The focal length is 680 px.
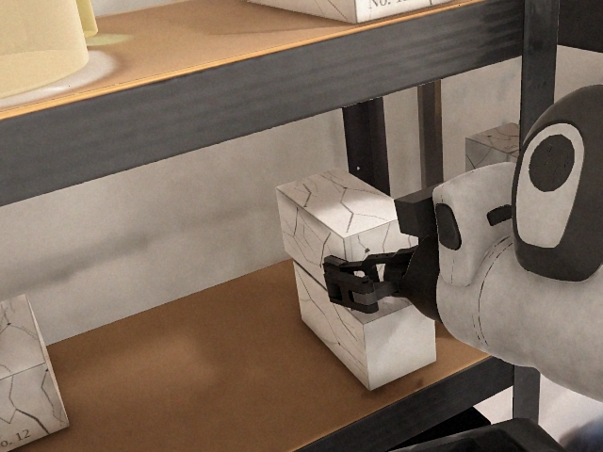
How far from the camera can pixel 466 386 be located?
65.5cm

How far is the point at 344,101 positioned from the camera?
0.478 metres

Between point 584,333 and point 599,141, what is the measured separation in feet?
0.332

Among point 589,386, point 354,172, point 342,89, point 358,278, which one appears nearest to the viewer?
point 589,386

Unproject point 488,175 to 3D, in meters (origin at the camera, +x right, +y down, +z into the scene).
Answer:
(0.125, -0.034, 0.453)

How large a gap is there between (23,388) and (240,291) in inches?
11.20

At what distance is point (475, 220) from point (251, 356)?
1.110ft

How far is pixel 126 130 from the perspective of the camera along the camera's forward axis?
1.360ft

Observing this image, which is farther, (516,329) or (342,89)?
(342,89)

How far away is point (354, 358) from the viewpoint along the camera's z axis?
0.640m

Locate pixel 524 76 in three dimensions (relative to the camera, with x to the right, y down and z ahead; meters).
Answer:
(0.180, -0.120, 0.546)

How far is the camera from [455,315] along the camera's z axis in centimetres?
45.7

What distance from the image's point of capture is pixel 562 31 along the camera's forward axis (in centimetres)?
65.5

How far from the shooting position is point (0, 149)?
1.262ft

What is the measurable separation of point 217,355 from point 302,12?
14.33 inches

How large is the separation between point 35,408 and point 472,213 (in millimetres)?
432

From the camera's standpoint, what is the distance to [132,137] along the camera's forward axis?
1.369ft

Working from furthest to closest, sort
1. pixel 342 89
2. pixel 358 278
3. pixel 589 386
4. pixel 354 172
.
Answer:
pixel 354 172
pixel 358 278
pixel 342 89
pixel 589 386

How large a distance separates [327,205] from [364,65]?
192mm

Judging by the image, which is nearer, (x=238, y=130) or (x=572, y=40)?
(x=238, y=130)

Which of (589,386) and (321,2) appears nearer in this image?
(589,386)

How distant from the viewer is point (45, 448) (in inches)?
24.37

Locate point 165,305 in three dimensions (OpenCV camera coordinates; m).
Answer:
(-0.163, 0.095, 0.811)
